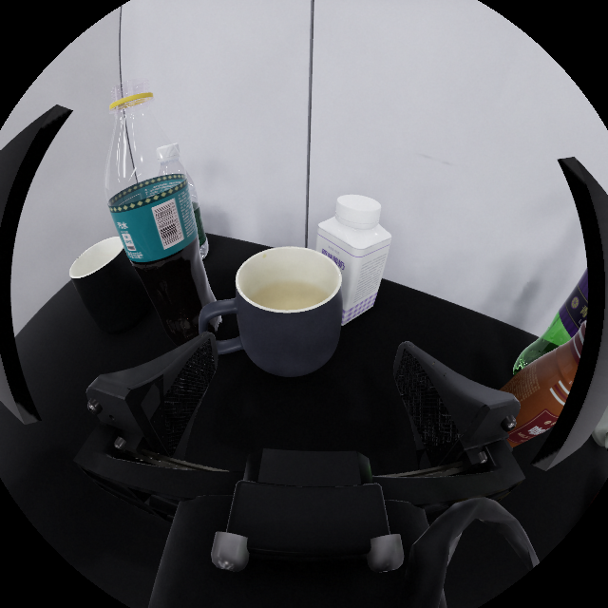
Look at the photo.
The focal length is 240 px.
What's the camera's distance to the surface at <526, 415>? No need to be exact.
Roughly 11 cm.
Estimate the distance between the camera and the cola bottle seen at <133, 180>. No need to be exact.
Roughly 10 cm.
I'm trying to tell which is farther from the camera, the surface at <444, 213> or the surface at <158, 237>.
The surface at <444, 213>.
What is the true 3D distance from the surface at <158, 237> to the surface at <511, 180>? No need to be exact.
Roughly 33 cm.
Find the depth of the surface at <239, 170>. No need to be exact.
Roughly 30 cm.
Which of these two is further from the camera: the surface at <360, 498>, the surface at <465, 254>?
The surface at <465, 254>.
